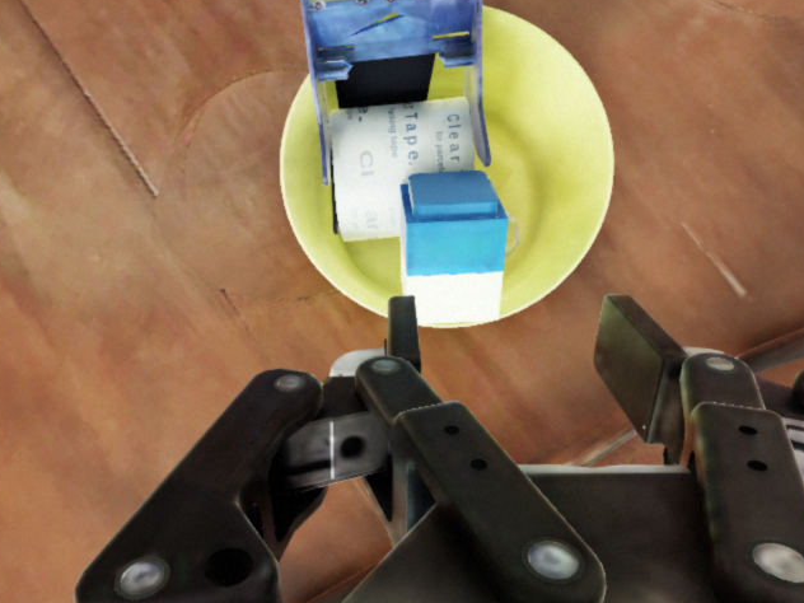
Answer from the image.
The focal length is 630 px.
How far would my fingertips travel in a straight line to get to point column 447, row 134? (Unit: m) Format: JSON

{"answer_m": 0.082}

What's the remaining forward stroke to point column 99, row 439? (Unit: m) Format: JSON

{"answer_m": 0.066}

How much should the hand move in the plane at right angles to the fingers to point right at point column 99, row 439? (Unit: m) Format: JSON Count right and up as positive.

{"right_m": -0.152, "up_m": -0.087}

